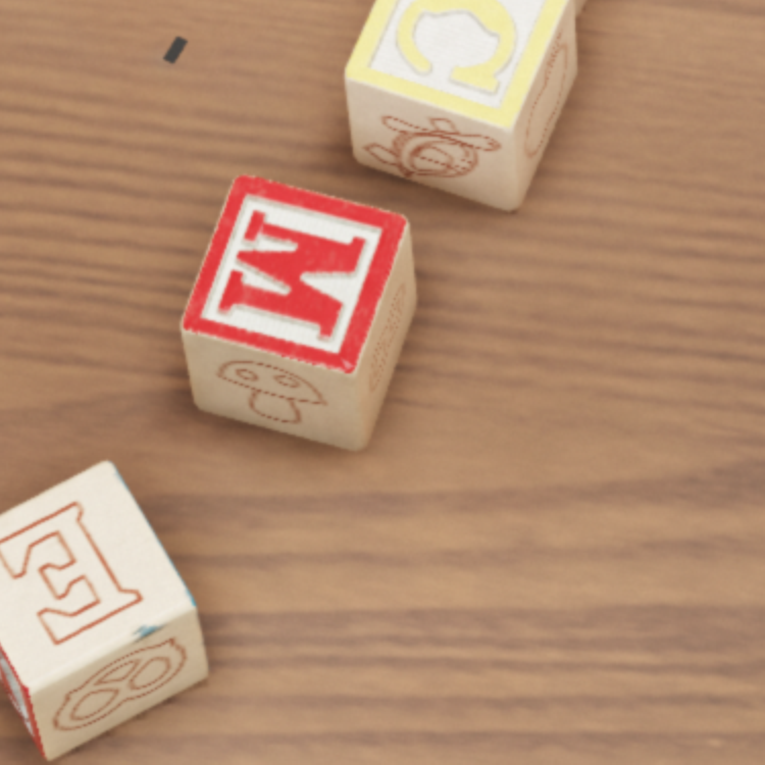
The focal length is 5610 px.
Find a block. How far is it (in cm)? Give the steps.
Position in the image: (62, 621)
Edges: (22, 503), (135, 715)
Apparent size = sqrt((135 - 22)^2 + (715 - 503)^2) = 240 px
Real size ≈ 4.0 cm
Distance = focal length * real size / apparent size = 5610 * 4.0 / 240 = 93.5 cm
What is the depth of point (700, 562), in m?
0.909
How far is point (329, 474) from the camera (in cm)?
91.9
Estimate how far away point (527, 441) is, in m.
0.921
